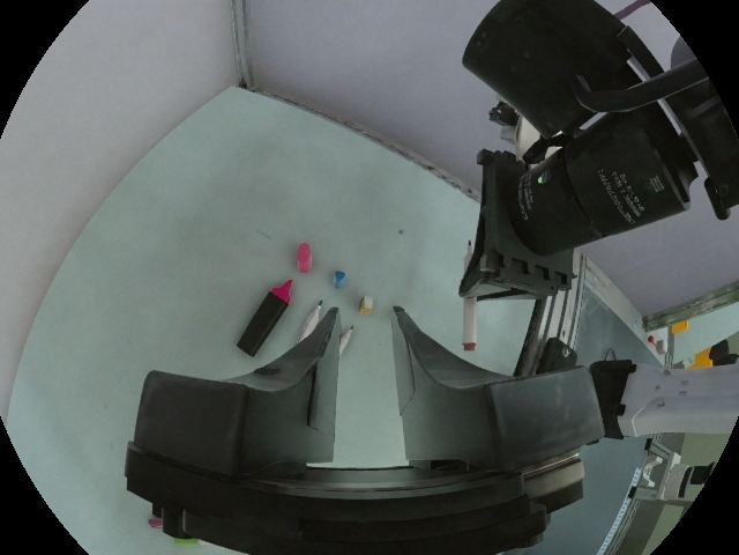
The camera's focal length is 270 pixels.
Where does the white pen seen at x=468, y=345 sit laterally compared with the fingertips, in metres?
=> 0.088 metres to the right
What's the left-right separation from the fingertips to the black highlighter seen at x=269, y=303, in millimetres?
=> 109 millimetres to the left
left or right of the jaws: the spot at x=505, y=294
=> Right
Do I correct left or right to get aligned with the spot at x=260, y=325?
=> Left
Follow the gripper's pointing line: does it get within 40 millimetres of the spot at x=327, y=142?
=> No
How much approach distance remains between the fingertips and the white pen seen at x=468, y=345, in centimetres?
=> 1.0 centimetres
